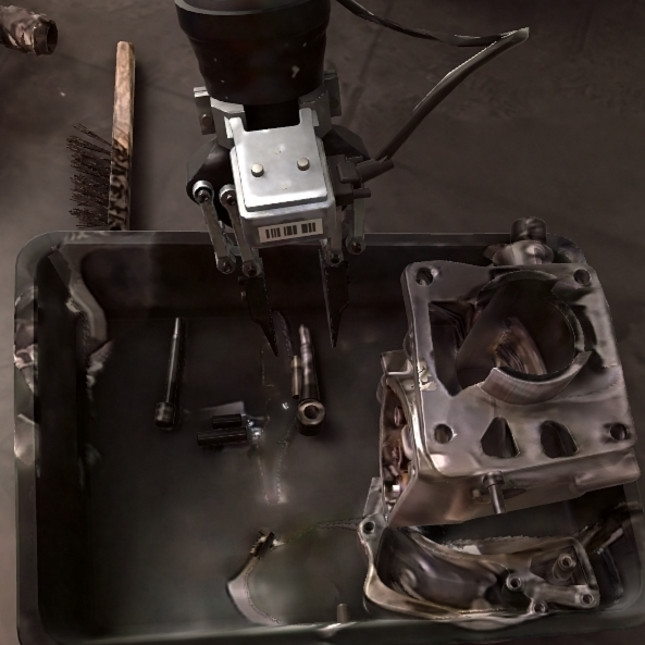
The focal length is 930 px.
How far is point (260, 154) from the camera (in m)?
0.41
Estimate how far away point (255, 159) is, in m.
0.40
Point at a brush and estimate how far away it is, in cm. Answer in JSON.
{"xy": [126, 51], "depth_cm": 67.9}
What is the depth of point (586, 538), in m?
0.59
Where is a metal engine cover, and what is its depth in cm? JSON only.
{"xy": [450, 592], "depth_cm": 56.0}
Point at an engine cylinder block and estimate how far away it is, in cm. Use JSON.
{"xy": [529, 343], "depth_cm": 53.3}
